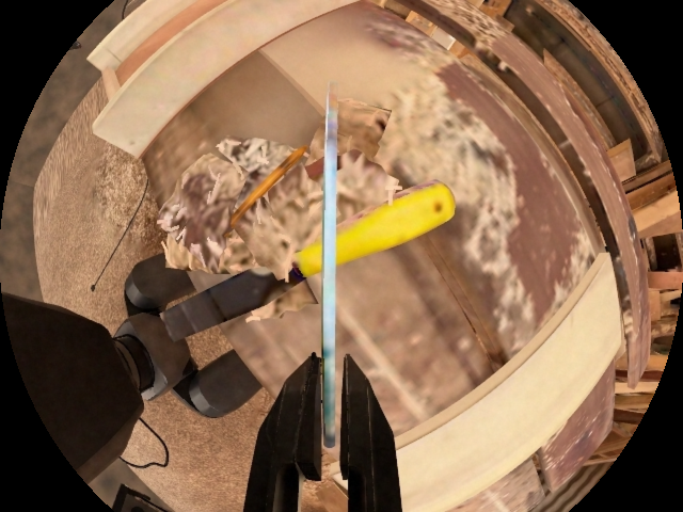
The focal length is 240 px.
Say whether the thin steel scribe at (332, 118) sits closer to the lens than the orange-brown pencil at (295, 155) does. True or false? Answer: true
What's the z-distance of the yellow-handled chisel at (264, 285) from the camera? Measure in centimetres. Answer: 16.3 centimetres
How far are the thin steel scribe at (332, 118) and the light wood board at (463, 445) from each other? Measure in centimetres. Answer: 27.9 centimetres
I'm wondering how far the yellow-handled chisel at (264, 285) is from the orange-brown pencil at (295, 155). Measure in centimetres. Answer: 10.1 centimetres
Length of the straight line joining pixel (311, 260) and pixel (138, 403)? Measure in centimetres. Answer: 27.9 centimetres
